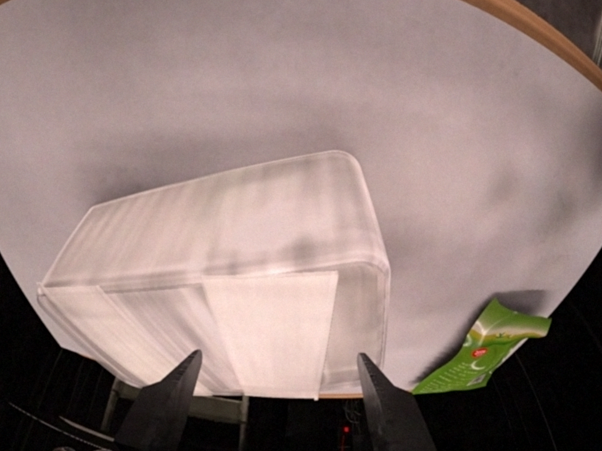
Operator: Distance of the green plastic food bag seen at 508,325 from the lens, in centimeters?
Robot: 27.5 cm.
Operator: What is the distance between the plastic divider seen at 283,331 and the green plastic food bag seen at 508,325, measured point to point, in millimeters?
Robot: Looks like 307 mm.
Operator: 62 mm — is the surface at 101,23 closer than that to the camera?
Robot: No
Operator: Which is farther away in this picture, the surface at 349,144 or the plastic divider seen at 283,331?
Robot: The surface at 349,144 is more distant.
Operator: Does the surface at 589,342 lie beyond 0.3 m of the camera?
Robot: Yes
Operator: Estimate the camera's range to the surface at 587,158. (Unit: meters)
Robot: I'd estimate 0.172 m.
